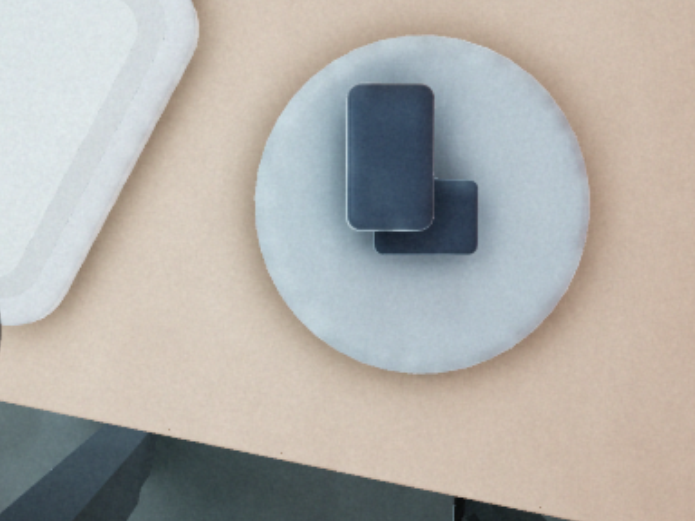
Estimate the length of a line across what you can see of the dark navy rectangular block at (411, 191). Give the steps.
Real size ≈ 3.5 cm
Edge pixels: (411, 83), (411, 255)
Apparent size = 255 − 83 = 172 px
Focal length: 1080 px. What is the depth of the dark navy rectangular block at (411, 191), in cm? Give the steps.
Distance = focal length × real size ÷ apparent size = 1080 × 3.5 ÷ 172 = 22.0 cm
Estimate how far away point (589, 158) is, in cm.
24.6
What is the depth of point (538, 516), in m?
0.305
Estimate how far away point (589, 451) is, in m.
0.251
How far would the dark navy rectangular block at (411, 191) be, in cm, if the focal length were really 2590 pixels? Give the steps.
Distance = focal length × real size ÷ apparent size = 2590 × 3.5 ÷ 172 = 52.7 cm
